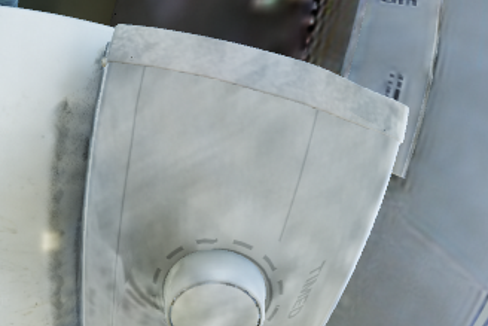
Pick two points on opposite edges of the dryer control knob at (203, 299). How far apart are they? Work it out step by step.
Actual span ≈ 5.2 cm
Edge pixels: (165, 299), (264, 299)
Span in the image = 264 − 165 = 99 px
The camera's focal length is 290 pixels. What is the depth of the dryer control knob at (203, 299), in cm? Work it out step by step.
Distance from the camera = focal length × actual span ÷ span in the image = 290 × 5.2 ÷ 99 = 15.2 cm
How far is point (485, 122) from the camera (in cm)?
26.5
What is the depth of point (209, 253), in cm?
15.8
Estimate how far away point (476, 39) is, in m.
0.25
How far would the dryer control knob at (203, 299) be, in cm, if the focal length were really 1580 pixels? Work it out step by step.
Distance from the camera = focal length × actual span ÷ span in the image = 1580 × 5.2 ÷ 99 = 83.0 cm
